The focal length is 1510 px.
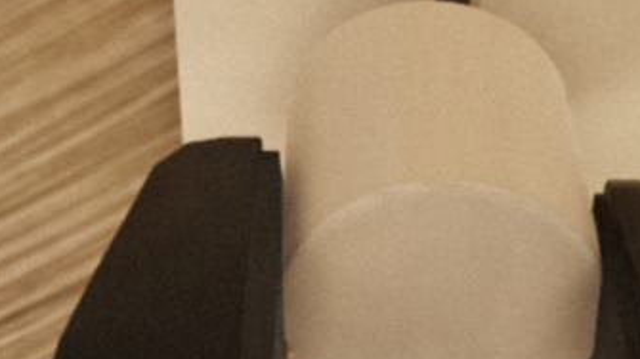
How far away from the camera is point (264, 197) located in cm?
13.3

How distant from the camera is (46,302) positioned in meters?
0.23

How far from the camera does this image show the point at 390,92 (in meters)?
0.14

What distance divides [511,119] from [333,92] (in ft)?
0.06

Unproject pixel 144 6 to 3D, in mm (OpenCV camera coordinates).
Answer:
(-24, -23, 203)

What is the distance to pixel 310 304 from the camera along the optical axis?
13.3cm

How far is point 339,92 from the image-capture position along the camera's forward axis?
0.14 metres

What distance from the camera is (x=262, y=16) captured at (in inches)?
6.64

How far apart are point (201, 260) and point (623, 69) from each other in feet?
0.22

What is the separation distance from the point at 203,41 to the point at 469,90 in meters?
0.04

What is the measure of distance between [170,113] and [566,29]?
0.07 meters

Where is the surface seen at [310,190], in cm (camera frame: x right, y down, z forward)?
(-0.1, 0.1, 13.3)

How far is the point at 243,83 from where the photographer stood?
0.17m

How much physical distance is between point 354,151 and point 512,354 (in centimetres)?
2.3

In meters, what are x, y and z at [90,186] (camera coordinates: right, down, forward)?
(-0.033, 0.001, 0.221)

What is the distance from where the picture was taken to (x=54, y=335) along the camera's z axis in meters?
0.24

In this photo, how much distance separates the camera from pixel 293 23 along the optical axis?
0.17 m
